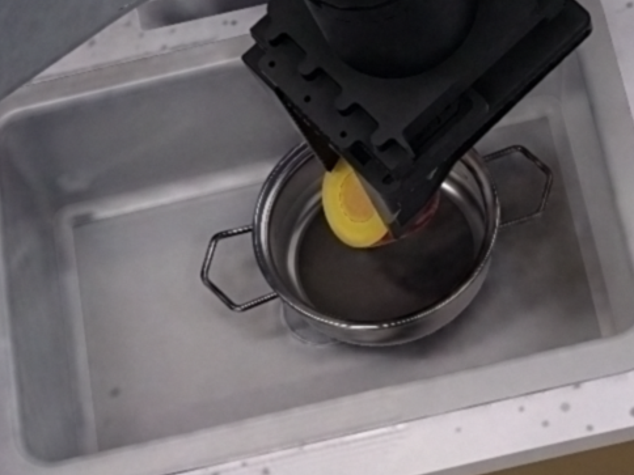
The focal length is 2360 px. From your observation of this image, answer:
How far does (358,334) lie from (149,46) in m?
0.145

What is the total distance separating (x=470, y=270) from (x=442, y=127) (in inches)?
4.05

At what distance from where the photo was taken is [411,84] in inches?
32.49

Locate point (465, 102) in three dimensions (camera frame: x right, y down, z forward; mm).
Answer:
(53, -48, 839)

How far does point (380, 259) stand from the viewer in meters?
0.964

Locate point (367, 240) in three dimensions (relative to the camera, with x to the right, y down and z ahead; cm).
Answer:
(2.0, 0.1, 91.5)

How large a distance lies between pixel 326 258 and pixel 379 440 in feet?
0.446

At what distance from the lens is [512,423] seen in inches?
33.28

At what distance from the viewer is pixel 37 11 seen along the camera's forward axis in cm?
60.4

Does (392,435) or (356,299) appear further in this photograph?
(356,299)

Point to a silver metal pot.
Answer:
(418, 285)

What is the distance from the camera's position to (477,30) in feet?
2.711

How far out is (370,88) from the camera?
829mm

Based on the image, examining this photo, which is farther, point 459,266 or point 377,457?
point 459,266

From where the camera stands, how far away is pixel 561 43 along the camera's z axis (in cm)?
84.3

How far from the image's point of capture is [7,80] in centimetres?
60.6

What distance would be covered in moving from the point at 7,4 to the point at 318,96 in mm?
260

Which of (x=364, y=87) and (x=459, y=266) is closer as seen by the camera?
(x=364, y=87)
